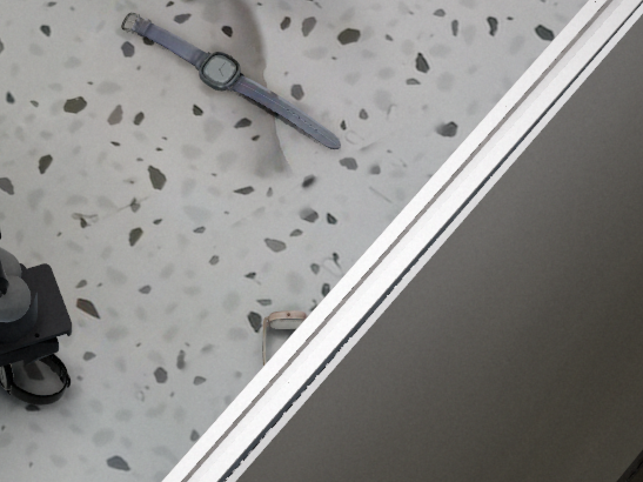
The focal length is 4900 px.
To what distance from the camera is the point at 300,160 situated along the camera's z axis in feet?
14.02

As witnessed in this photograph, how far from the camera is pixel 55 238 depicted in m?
4.25

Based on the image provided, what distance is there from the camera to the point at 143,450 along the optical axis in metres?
4.16

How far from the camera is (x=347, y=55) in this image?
4314 mm

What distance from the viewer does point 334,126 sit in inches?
168.72

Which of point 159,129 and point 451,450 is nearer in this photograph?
point 451,450

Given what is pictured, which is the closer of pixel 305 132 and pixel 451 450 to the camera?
pixel 451 450

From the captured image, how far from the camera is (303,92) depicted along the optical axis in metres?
4.30

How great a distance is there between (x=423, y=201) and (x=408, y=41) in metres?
0.96

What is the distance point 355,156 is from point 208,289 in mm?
179

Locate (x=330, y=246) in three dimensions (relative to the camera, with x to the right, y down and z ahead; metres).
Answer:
(0.008, 0.005, 4.238)

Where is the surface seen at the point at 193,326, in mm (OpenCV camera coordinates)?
(-110, 73, 4208)

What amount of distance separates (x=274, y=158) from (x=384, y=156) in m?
0.10

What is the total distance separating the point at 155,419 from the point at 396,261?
0.85 m

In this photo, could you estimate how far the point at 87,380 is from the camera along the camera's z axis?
418.9 centimetres

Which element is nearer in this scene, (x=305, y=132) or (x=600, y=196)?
(x=600, y=196)

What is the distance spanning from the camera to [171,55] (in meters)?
4.32
